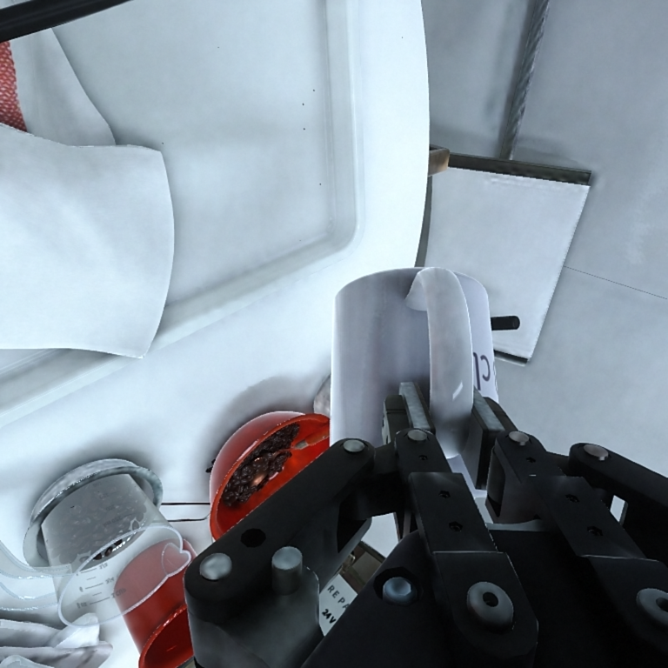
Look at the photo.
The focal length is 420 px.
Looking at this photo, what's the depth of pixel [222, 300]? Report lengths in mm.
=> 324 millimeters
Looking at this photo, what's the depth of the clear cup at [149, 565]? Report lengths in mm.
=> 334 millimeters
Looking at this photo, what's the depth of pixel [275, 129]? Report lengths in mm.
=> 320 millimeters
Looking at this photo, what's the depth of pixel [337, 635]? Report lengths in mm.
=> 67 millimeters
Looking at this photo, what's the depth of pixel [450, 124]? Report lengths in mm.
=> 998 millimeters
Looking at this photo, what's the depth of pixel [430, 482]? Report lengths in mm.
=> 94 millimeters
